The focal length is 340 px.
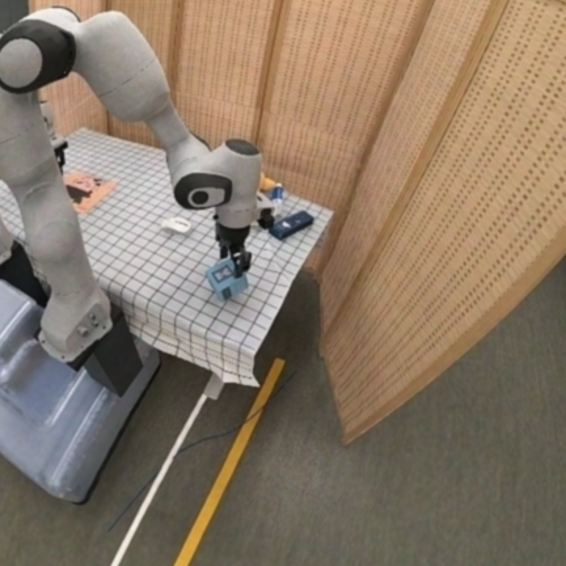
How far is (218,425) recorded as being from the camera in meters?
1.40

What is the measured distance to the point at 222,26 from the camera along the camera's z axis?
1.16m

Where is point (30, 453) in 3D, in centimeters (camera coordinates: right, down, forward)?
(-84.4, 55.0, 82.4)

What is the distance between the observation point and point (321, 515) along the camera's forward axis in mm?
1196

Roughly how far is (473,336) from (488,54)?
2.251 feet

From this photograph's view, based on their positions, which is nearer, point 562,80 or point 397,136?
point 562,80

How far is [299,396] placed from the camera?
5.109ft

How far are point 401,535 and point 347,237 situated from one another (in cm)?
139.8

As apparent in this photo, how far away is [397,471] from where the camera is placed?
4.464 feet

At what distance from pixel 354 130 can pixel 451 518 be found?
183.1 centimetres

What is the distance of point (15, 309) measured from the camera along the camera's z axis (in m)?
0.75

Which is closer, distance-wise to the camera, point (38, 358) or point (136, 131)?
point (38, 358)

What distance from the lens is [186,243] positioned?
1053mm

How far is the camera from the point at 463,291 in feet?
2.47

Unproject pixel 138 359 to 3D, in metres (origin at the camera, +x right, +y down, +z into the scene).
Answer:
(-0.480, 0.249, 1.049)

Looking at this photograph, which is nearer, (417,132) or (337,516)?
(417,132)

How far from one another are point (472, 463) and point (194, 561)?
4.576ft
